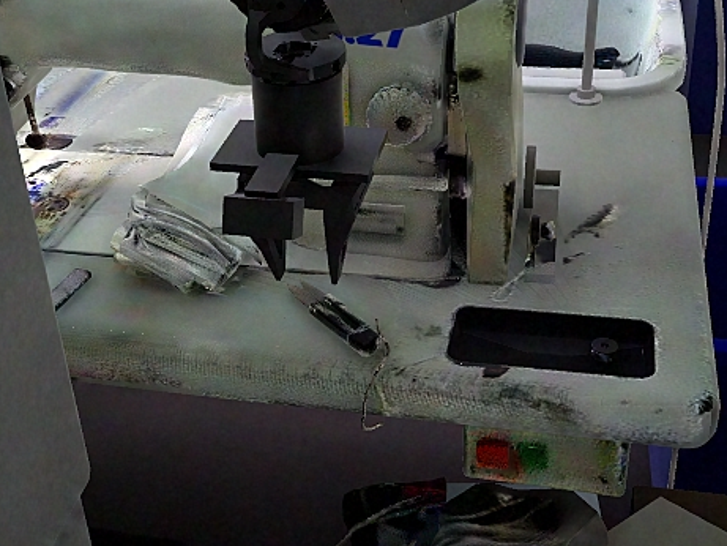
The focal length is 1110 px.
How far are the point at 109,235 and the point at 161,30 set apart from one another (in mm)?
184

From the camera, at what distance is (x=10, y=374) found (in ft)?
1.510

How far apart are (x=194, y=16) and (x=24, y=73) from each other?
0.160 m

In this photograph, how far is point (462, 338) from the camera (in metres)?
0.811

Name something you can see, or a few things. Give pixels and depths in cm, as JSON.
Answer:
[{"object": "thread snips", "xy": [372, 341], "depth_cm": 76.3}, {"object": "brown cardboard", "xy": [723, 515], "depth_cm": 99.0}]

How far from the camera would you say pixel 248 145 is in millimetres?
715

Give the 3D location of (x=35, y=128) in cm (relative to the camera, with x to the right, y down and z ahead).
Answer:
(-27.5, -12.1, 91.9)

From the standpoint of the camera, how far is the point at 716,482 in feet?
4.458

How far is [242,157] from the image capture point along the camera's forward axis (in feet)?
2.304

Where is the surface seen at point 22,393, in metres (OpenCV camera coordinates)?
(-0.147, 0.052, 0.473)

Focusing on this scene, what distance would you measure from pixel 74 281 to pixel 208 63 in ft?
0.644

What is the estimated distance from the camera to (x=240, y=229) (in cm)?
63.3

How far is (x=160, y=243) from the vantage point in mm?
829

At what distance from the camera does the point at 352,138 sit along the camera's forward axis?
721mm
